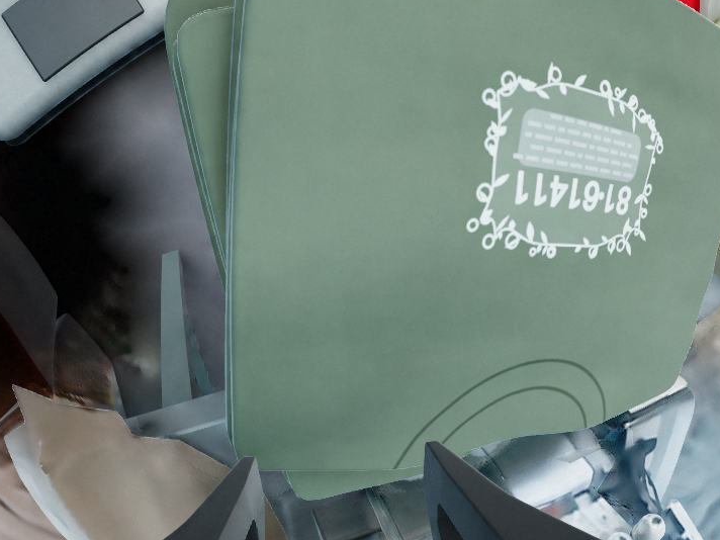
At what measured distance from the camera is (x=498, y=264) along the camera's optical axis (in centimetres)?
20.5

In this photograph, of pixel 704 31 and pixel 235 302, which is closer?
pixel 235 302

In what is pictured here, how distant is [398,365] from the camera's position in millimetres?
205

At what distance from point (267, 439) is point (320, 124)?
0.403ft

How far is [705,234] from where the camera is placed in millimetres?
256

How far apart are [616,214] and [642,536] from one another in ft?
0.817

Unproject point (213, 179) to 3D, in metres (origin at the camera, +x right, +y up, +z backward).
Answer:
(-0.053, 0.033, -0.178)

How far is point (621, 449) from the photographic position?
388 millimetres

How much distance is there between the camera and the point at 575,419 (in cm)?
26.2

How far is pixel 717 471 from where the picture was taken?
0.489 metres

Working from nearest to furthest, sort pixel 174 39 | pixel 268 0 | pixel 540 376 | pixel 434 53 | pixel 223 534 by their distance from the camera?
pixel 223 534 < pixel 268 0 < pixel 434 53 < pixel 174 39 < pixel 540 376

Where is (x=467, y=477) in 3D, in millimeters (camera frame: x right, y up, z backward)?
(20, -37, -85)

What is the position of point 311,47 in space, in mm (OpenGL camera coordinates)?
(-15, 72, -153)

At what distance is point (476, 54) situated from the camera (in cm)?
17.1

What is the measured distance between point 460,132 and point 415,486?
1.019ft

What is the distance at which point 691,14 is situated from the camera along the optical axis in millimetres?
200

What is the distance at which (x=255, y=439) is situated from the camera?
19.2 cm

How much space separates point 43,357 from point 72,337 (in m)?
0.302

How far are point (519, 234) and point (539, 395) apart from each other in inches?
3.63

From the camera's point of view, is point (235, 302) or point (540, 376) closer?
point (235, 302)

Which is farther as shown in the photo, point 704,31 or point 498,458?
point 498,458

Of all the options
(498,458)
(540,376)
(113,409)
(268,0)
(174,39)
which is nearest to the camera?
(268,0)

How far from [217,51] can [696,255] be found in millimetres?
276
